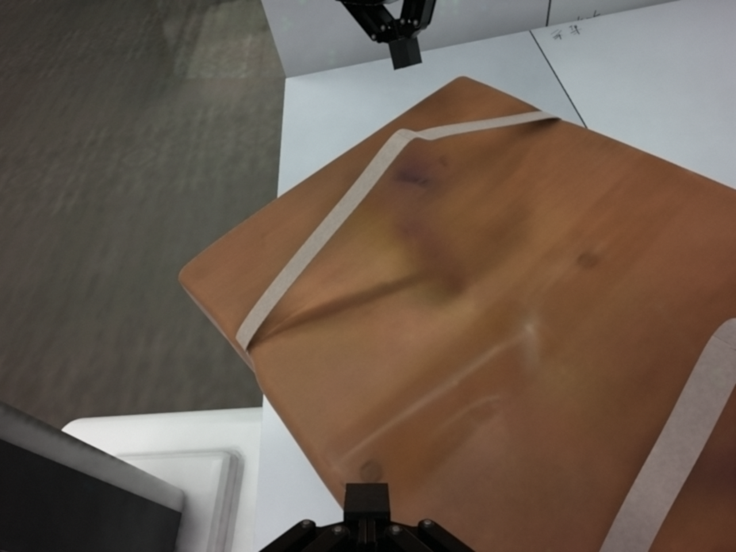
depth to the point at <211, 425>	897 millimetres
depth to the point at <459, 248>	290 millimetres
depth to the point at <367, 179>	252 millimetres
